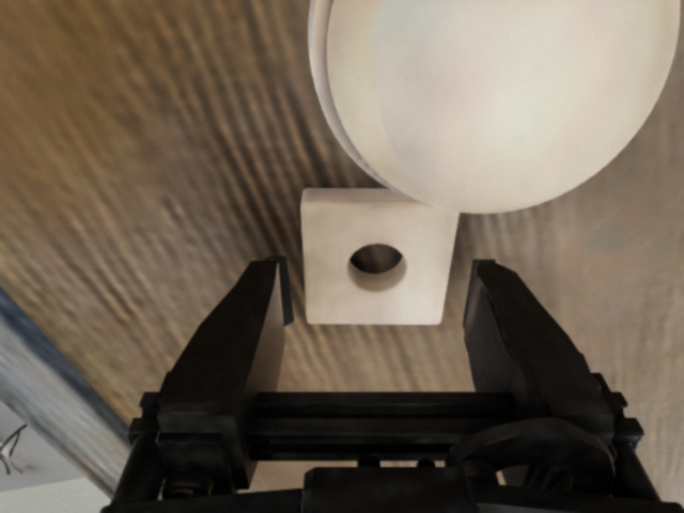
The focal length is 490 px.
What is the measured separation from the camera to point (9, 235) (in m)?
0.148

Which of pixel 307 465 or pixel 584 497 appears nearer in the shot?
pixel 584 497

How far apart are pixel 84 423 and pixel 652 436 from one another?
239mm

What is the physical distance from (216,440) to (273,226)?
72mm

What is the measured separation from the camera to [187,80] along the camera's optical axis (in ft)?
0.396

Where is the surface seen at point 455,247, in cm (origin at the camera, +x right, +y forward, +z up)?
(3.5, 14.9, 0.3)

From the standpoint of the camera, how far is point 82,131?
5.07 inches

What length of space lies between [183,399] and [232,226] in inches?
2.63

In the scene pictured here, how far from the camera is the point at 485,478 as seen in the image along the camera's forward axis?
8.0 cm

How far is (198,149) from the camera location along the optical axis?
0.430 feet

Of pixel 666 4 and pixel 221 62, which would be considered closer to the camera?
pixel 666 4

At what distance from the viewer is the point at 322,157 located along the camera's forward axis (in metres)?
0.132

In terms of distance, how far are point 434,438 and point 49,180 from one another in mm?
123

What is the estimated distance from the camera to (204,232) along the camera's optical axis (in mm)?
147

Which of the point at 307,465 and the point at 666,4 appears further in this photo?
the point at 307,465

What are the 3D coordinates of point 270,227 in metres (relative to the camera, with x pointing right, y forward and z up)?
(-0.021, 0.145, 0.009)

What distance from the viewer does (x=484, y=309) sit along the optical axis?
0.385ft
